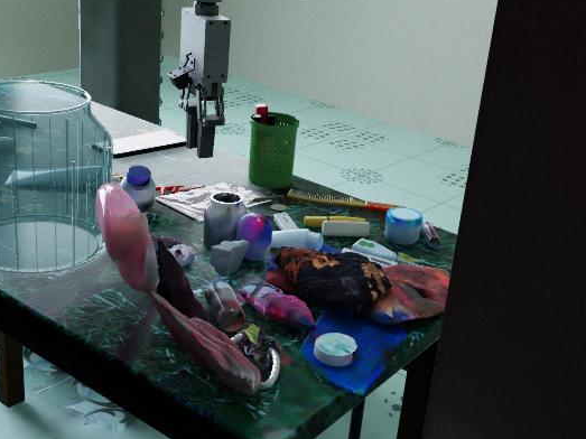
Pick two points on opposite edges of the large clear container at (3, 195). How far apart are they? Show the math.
Real size ≈ 26.1 cm
Edges: (29, 80), (29, 274)
Apparent size = 274 - 80 = 194 px
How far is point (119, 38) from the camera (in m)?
1.942
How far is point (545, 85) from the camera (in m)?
0.473
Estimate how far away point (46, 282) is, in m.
1.075
